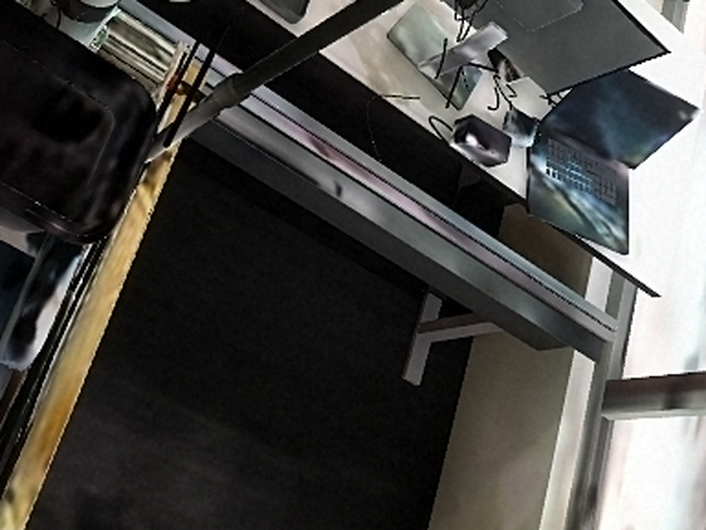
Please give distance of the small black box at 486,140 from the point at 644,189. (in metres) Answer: Approximately 0.62 m.
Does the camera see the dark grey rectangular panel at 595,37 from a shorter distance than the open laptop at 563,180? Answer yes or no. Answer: Yes.
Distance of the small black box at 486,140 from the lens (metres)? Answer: Approximately 2.33 m.
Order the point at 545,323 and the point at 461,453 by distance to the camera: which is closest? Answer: The point at 545,323.
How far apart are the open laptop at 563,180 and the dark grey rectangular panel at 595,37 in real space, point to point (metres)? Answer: Approximately 0.44 m.
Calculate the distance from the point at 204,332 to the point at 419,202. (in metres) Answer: Approximately 0.69 m.
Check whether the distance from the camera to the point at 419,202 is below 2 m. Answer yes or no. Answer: No.
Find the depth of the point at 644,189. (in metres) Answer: Approximately 2.74 m.
